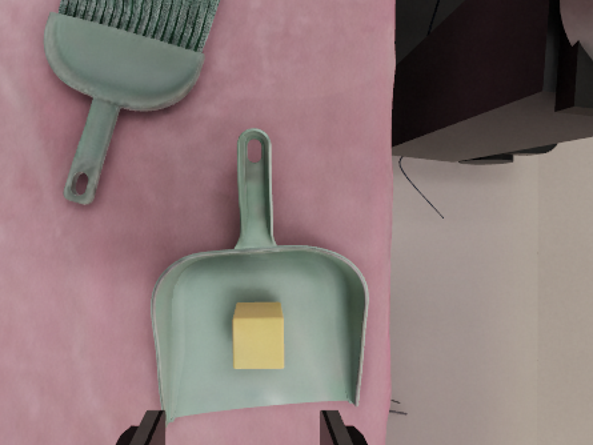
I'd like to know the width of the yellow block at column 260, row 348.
Approximately 1.2 in.
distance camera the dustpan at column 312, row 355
9.3 in from the camera.
